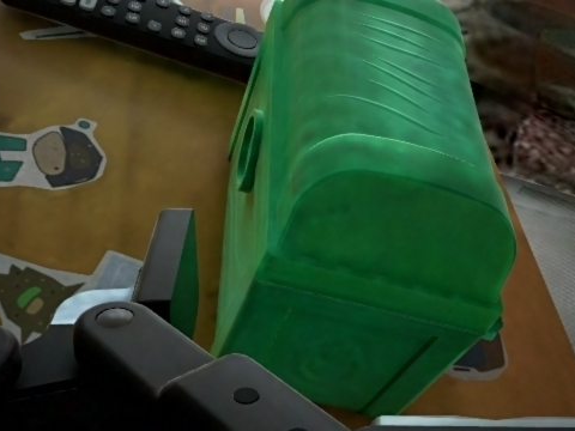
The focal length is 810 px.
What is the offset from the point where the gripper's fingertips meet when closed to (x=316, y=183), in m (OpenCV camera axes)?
(-0.017, -0.012, 0.052)

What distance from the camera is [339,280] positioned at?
0.232 meters

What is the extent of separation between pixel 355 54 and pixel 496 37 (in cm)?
120.3

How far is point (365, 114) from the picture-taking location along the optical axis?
0.242 metres

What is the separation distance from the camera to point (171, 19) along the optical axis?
1.279 feet

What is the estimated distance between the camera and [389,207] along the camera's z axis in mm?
226

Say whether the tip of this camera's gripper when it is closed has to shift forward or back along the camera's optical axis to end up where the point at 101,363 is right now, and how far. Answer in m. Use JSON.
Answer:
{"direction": "back", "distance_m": 0.065}

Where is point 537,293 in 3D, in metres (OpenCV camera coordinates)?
(0.113, 0.035, 0.368)

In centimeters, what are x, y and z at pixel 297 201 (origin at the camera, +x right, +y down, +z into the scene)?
(0.3, -0.4, 22.3)

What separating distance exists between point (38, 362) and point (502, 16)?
4.590ft

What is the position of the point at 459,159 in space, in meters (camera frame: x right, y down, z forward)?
(0.050, -0.016, 0.239)

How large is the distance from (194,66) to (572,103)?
1.161 m

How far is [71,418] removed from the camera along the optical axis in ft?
0.360

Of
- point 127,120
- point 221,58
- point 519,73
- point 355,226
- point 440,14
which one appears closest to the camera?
point 355,226

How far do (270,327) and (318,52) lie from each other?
0.092 metres

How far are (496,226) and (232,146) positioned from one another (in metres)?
0.149

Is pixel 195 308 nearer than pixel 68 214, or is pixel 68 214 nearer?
pixel 195 308

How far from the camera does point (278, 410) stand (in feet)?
0.289

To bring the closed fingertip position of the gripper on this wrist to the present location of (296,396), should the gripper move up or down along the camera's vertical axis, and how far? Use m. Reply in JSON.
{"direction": "down", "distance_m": 0.017}

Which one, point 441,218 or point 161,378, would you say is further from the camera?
point 441,218

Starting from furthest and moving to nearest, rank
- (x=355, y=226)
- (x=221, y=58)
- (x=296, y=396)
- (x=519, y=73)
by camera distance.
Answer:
1. (x=519, y=73)
2. (x=221, y=58)
3. (x=355, y=226)
4. (x=296, y=396)

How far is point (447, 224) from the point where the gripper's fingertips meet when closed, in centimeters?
6.4

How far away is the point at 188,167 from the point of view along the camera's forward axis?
34.7 centimetres

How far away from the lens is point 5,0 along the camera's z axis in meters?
0.369

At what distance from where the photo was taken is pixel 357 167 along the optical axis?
22.2cm

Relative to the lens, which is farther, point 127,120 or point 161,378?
point 127,120

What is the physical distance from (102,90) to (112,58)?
26 mm
